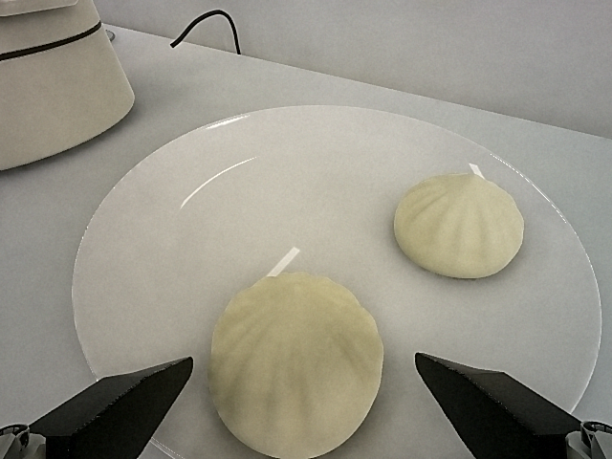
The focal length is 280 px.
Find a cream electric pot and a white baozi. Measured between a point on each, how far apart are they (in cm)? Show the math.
Cream electric pot: pixel (37, 101), depth ≈ 25.6 cm
White baozi: pixel (454, 215), depth ≈ 16.2 cm
Difference in the image plane ≈ 35.1 cm
Depth difference = 25.6 − 16.2 = 9.4 cm
Straight-line distance = √(difference in the image plane² + depth difference²) = √(35.1² + 9.4²) = 36.3 cm
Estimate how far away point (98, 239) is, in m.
0.17
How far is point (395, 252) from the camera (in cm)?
19.4
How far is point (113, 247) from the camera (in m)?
0.17
